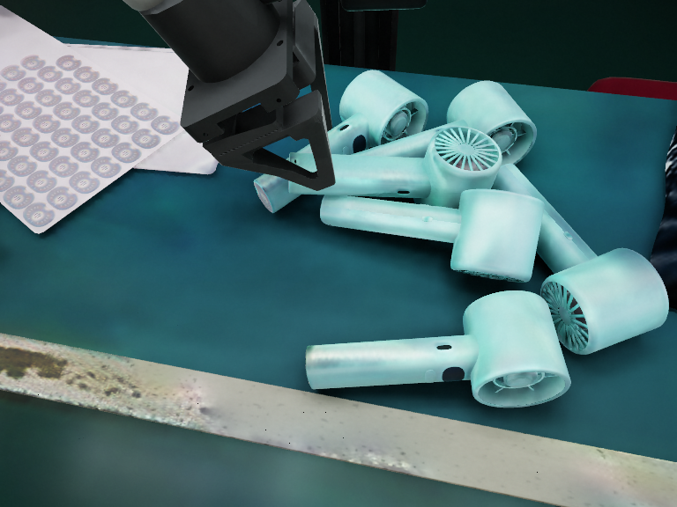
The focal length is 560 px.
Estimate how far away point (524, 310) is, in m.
0.323
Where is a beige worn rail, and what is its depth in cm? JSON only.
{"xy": [206, 407], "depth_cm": 34.9}
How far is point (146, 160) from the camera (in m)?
0.473
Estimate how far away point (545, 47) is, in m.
1.699
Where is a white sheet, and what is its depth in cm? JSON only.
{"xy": [159, 49], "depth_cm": 56.5}
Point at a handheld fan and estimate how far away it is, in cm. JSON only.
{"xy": [525, 340], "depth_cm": 31.1}
